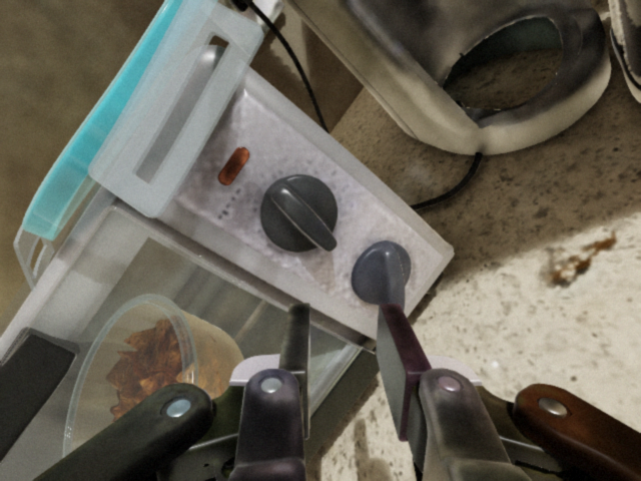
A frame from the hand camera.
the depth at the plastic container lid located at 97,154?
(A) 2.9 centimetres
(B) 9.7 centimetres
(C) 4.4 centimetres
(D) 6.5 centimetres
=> (B) 9.7 centimetres
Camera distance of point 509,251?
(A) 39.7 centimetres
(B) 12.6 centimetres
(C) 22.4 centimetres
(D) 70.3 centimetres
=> (C) 22.4 centimetres
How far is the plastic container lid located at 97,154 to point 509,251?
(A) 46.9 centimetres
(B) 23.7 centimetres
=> (B) 23.7 centimetres
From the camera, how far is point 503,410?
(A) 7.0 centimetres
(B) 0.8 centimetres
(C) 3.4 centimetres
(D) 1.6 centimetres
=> (A) 7.0 centimetres
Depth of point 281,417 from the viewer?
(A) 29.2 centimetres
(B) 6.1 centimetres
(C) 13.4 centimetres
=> (B) 6.1 centimetres
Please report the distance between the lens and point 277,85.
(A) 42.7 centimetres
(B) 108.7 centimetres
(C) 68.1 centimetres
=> (A) 42.7 centimetres
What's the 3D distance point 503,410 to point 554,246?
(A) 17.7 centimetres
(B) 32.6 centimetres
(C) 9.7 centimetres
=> (A) 17.7 centimetres
